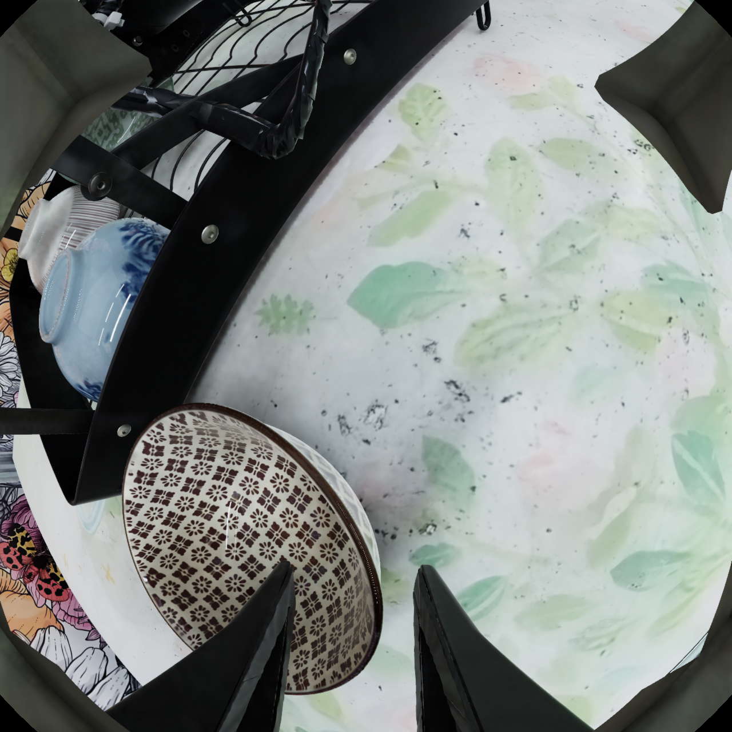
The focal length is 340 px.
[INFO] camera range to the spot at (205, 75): 231 mm
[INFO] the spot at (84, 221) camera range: 168 mm
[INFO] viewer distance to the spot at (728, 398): 94 mm
